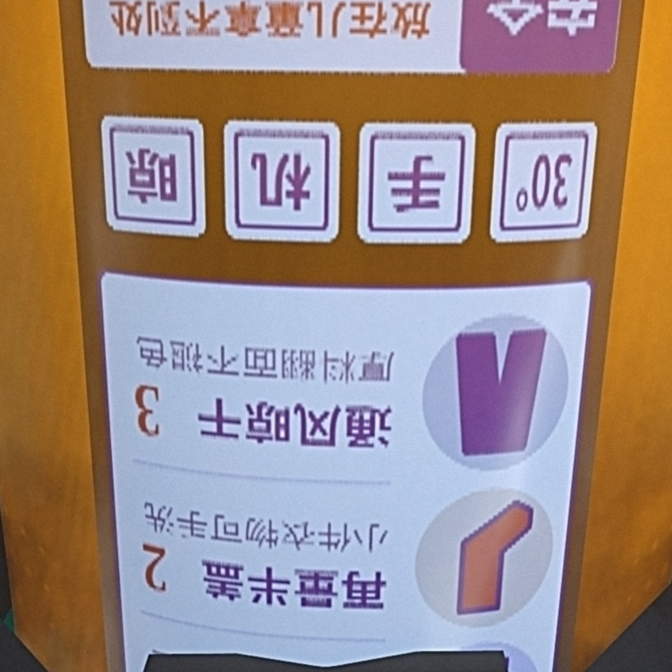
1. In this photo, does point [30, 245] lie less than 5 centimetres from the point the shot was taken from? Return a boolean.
false
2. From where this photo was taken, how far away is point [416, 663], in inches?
3.4 inches
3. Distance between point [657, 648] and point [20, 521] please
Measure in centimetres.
6.8 centimetres
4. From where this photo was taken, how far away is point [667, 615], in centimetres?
8.0 centimetres
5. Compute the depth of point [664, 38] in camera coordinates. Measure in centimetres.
8.3 centimetres
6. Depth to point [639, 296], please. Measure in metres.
0.091 metres
